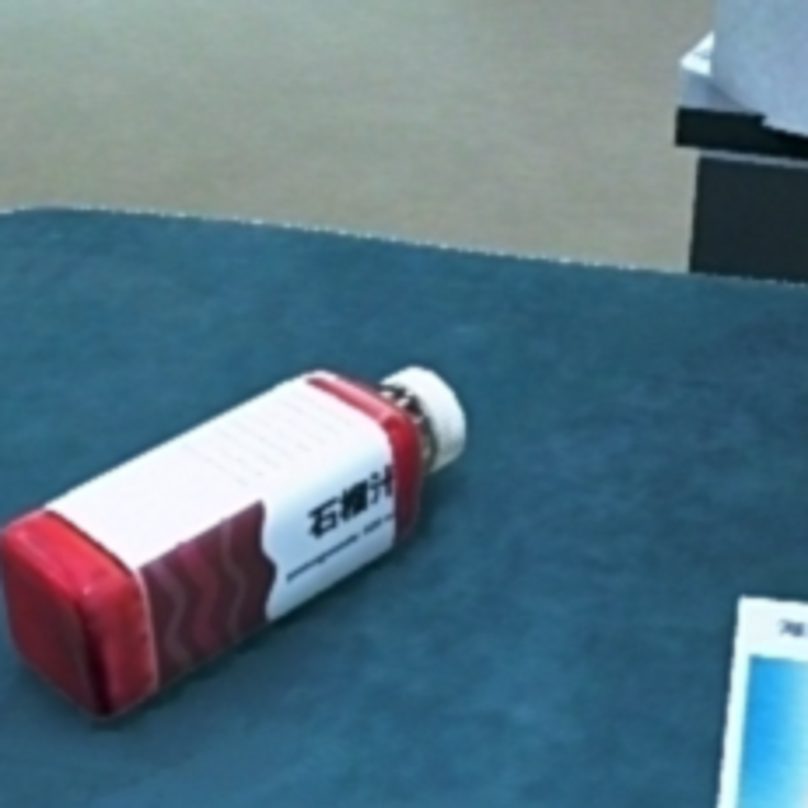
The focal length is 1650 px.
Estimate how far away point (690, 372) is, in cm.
72.4
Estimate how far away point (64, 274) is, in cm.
81.3
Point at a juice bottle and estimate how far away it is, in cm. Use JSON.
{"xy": [166, 557], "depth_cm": 53.2}
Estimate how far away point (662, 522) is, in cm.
63.3
